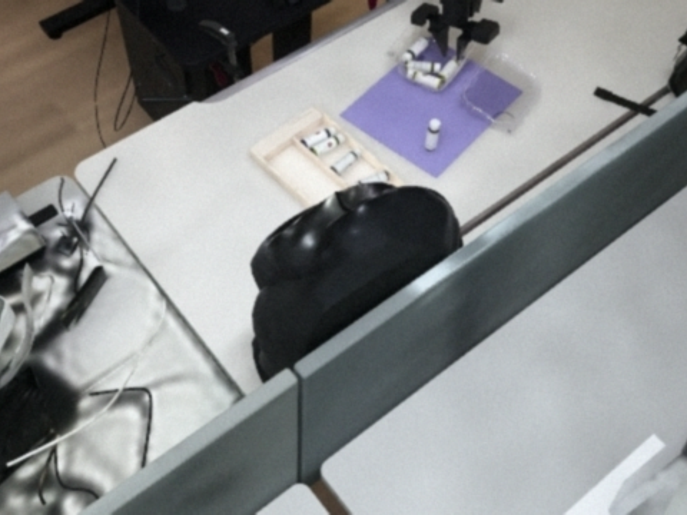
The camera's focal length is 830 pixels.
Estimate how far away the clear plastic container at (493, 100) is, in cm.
179.2
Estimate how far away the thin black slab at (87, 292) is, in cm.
153.0
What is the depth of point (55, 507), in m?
1.330
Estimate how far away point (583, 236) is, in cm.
144.0
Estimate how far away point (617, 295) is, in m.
1.562
